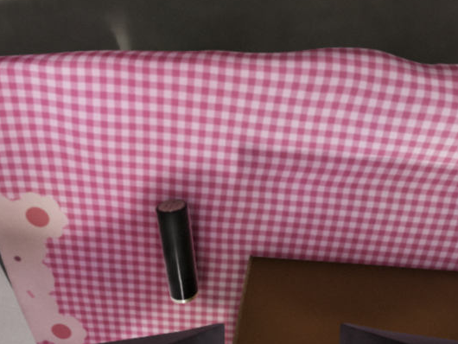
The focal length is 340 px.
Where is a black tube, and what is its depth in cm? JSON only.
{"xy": [177, 288], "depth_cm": 24.3}
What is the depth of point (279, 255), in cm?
25.8
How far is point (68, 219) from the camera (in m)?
0.24
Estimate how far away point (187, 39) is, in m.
0.59
